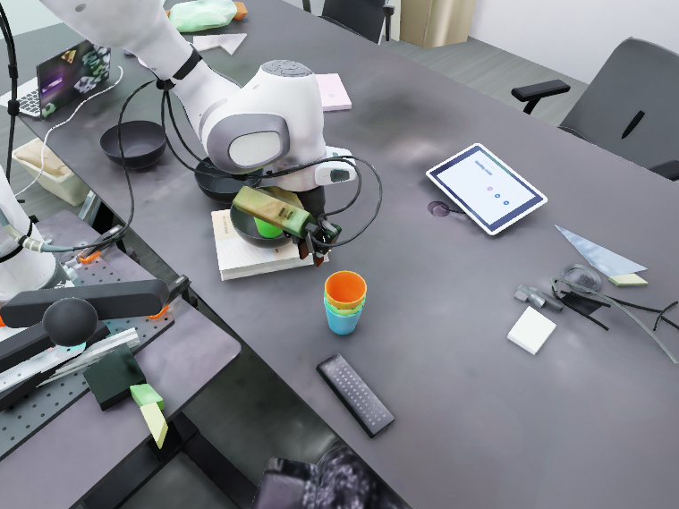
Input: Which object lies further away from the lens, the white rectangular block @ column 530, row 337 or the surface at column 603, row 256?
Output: The surface at column 603, row 256 is further.
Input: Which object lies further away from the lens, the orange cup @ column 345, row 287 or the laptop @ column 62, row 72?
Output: The laptop is further.
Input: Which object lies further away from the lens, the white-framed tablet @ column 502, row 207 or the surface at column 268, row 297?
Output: The white-framed tablet @ column 502, row 207 is further.
